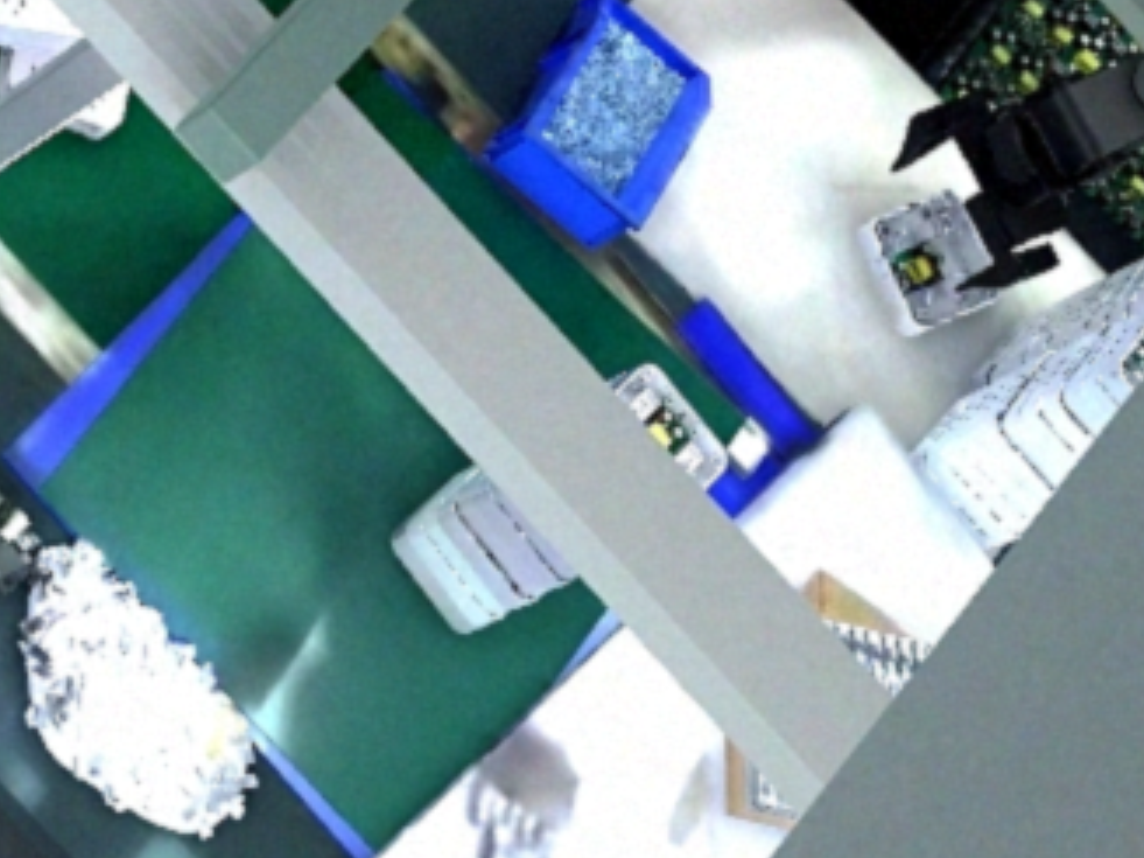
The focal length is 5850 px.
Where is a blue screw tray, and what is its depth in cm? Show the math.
Location: (648, 180)
Opposite edges: (531, 76), (678, 167)
Span in pixels = √((678 − 531)² + (167 − 76)²) = 173 px
Actual span ≈ 13.5 cm
Distance = focal length × actual span ÷ span in pixels = 5850 × 13.5 ÷ 173 = 456.5 cm
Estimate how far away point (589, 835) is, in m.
4.193
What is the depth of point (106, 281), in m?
4.185
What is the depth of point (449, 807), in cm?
414.6
